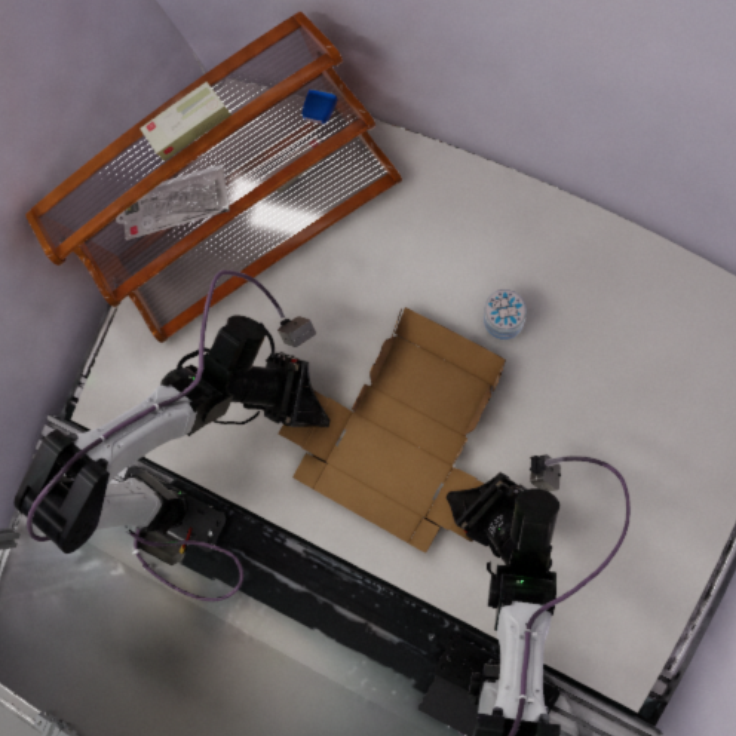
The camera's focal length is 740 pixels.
<question>Is the camera more than 500 millimeters away from the brown cardboard box @ (x=408, y=392)?</question>
<answer>yes</answer>
<question>Is the brown wooden shelf rack @ (x=253, y=172) in front of the surface at (x=542, y=634), as seen from the camera?</question>
<answer>no</answer>
<question>Could you work out the distance between the brown cardboard box @ (x=408, y=392) and the surface at (x=589, y=704)?</question>
<answer>579 millimeters</answer>
<question>Report the point-to-point distance between the surface at (x=542, y=634) and the brown wooden shelf rack @ (x=253, y=172).</question>
<answer>767 millimeters</answer>
<question>Check whether the distance from the camera to the surface at (x=487, y=175) exceeds 850 millimeters.</question>
<answer>yes</answer>
<question>Estimate depth: the surface at (x=589, y=704).</question>
<answer>1071 millimeters</answer>
